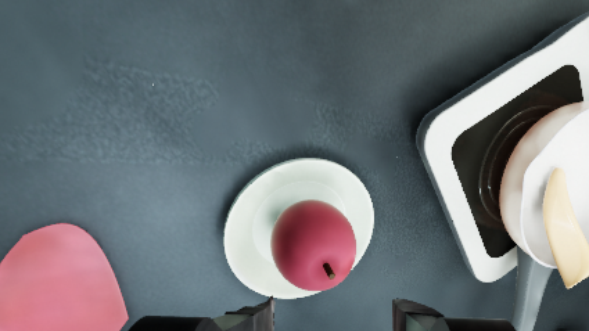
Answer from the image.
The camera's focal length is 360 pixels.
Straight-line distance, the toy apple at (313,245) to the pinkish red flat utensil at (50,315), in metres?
Best guess: 0.154 m.
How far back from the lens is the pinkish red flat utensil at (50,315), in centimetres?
Its depth is about 22.5 cm.
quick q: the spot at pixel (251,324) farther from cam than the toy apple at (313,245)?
No.
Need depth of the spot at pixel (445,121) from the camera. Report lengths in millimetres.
The camera is 209 mm from the spot at pixel (445,121).
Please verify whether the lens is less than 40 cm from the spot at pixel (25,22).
Yes.
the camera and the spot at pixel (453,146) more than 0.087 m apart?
Yes.
